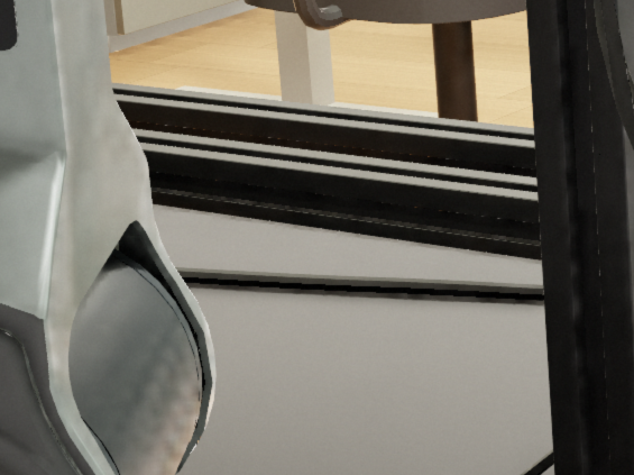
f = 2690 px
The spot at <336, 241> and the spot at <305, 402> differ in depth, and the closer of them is the spot at <305, 402>.
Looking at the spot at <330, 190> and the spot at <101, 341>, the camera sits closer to the spot at <101, 341>.
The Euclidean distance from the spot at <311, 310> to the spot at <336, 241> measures 97 millimetres.
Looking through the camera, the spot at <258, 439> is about 936 millimetres away.
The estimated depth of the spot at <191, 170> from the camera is 1240 millimetres.
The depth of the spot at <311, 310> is 1075 millimetres.
